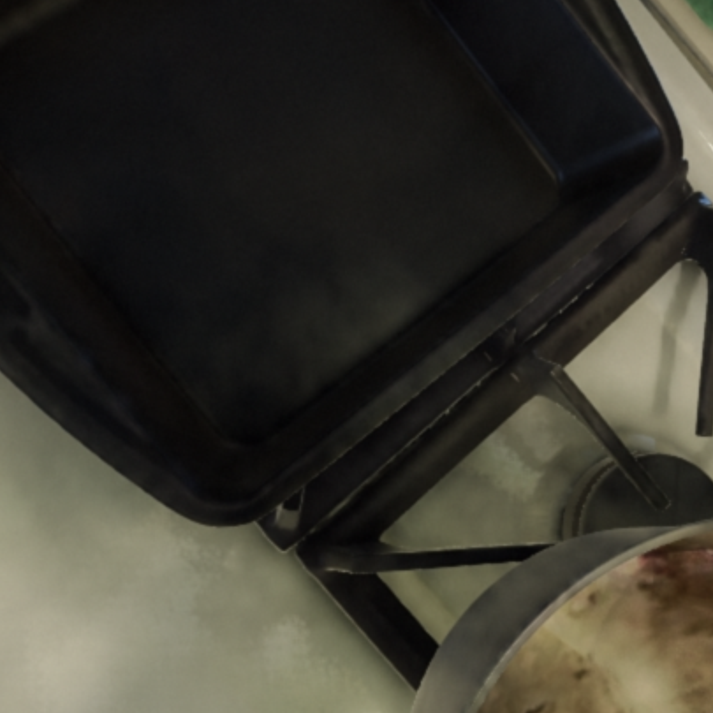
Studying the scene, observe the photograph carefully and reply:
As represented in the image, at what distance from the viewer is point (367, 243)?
23.6 centimetres

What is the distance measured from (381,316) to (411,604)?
134 mm

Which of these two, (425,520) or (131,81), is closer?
(131,81)

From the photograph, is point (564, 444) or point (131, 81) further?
point (564, 444)

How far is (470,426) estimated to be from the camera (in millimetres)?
254

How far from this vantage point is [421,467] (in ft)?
0.82

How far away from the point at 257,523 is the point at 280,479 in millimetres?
77

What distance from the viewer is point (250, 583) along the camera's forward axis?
0.795ft

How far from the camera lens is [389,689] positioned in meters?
0.24

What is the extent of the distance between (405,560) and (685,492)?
0.15 m

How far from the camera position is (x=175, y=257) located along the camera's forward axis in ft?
0.75

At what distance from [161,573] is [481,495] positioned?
0.15 metres

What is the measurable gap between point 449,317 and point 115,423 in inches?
4.50

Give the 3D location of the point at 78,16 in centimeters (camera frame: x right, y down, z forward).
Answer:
(-10.5, -12.8, 23.8)

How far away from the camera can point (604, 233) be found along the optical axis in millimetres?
198

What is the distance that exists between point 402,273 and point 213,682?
18.5 cm

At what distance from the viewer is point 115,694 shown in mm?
231

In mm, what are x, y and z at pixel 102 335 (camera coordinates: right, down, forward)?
(-82, -6, 195)

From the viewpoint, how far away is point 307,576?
0.24 meters

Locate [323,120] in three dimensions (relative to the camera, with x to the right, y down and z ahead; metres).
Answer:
(-0.013, -0.094, 0.243)
